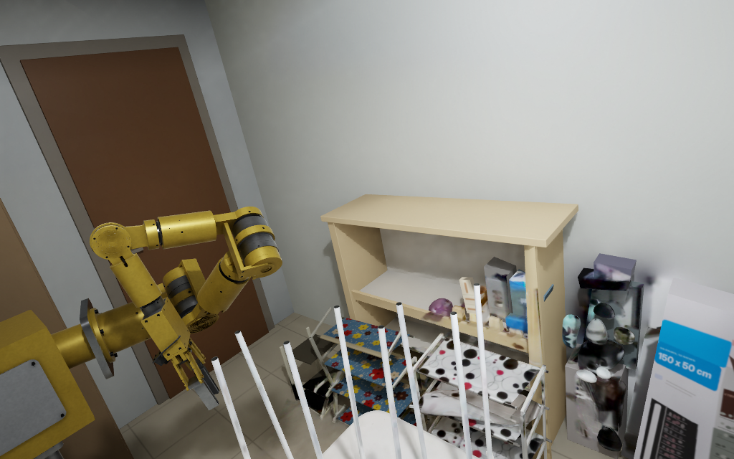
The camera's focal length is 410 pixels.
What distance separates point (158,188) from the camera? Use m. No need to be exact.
Maybe 2.5 m.

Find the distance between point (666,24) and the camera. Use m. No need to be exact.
Maybe 1.2 m.

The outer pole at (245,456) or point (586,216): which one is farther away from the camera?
Probably point (586,216).

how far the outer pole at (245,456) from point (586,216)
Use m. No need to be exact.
Looks like 1.4 m.

